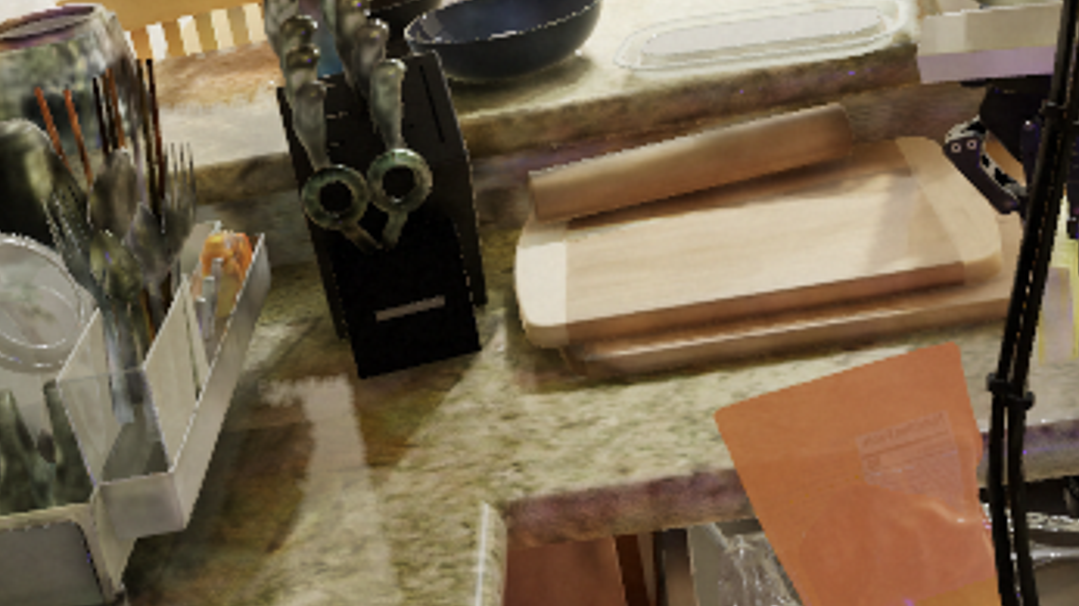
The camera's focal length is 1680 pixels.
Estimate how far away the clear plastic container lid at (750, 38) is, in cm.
143.9
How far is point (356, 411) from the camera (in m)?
1.240
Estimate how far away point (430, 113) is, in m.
1.249
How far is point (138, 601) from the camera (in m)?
1.052
